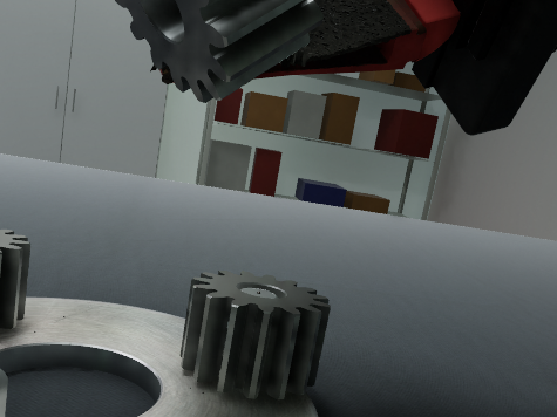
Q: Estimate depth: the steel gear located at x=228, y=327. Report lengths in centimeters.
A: Approximately 15 centimetres
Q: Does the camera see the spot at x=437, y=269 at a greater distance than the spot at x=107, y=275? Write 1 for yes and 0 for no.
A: 1
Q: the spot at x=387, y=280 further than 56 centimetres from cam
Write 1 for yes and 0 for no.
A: 0
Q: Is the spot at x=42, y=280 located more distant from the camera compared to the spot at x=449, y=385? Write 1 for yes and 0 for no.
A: 1
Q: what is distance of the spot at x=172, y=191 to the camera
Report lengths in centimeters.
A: Approximately 65 centimetres
